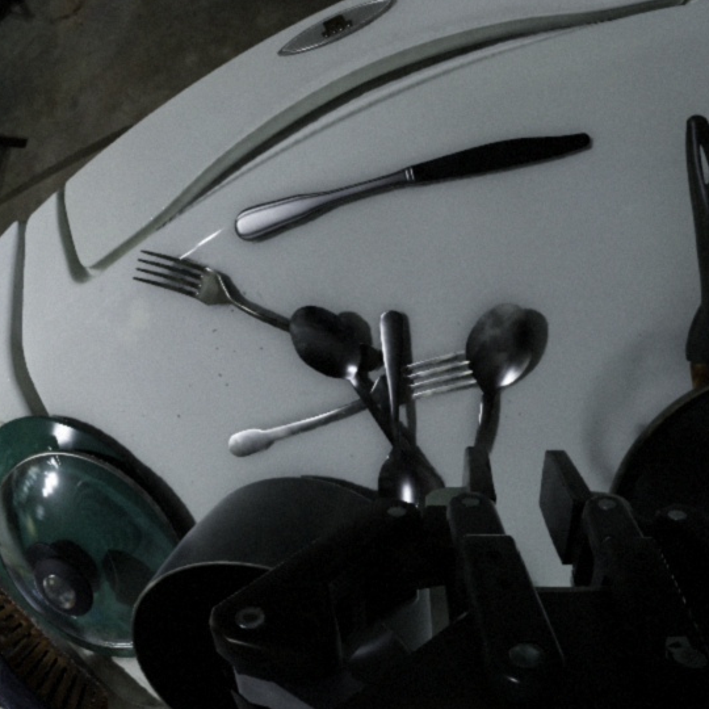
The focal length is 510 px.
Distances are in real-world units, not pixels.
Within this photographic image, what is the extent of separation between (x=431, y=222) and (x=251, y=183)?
12.0cm

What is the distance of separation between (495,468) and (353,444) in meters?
0.097

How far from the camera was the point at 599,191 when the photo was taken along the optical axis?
0.922 feet

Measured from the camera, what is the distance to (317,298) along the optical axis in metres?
0.323

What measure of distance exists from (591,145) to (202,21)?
1322mm

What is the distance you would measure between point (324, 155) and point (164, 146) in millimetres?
152

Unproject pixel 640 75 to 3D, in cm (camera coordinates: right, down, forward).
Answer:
(17.3, -18.7, 25.8)

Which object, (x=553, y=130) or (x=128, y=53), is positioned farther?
(x=128, y=53)

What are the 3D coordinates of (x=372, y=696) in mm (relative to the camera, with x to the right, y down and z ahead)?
(1, 51, 65)

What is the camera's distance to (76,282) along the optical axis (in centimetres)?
36.4

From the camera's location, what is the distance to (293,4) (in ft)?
3.684

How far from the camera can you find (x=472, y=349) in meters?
0.307

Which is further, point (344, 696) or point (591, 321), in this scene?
point (591, 321)

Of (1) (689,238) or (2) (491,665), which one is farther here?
(1) (689,238)

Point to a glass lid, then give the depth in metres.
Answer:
[84,587], 0.313 metres

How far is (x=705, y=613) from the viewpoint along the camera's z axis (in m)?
0.090

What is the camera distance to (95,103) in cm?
125.7

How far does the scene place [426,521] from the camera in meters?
0.119

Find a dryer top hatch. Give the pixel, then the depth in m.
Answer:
(483,0), 0.301 m
